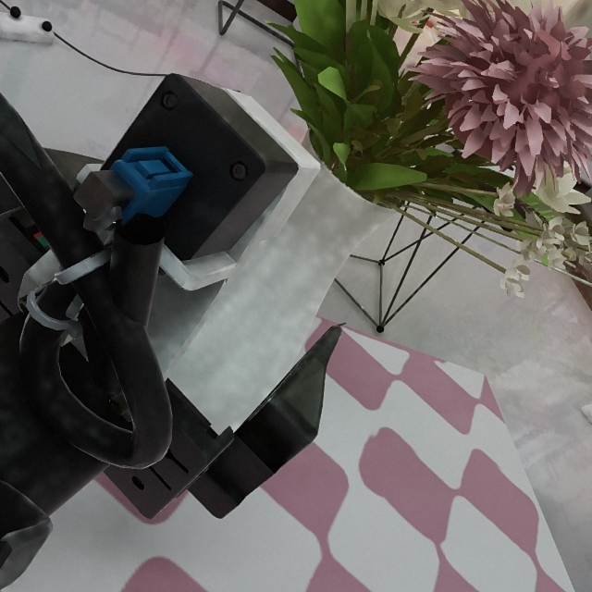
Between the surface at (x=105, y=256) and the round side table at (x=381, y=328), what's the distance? 1984 millimeters
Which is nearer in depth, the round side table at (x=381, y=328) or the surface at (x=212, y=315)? the surface at (x=212, y=315)
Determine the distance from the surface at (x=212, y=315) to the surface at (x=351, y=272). 1957 millimeters
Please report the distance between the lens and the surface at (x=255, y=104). 163 millimeters
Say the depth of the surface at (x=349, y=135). 257 millimeters
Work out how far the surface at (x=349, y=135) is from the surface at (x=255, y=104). 101 millimeters
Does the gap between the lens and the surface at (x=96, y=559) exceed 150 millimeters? yep
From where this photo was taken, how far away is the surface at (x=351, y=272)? 2254 millimeters
